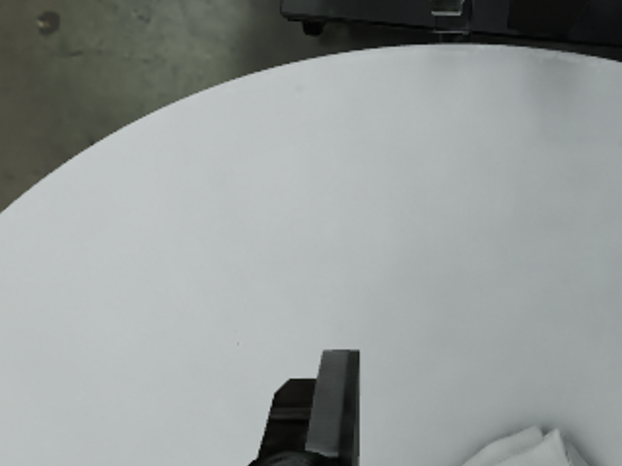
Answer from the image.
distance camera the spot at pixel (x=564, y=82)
53.5 cm
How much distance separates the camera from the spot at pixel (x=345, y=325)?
57.2 cm
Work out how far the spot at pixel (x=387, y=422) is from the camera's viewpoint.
57.2 cm
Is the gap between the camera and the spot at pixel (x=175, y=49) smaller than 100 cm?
No
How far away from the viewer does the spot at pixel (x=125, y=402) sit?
60.4 cm
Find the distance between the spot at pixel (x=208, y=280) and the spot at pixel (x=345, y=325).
9.2 cm
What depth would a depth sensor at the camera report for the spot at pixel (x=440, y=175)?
55.4 cm
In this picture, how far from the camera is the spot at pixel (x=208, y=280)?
58.7 cm
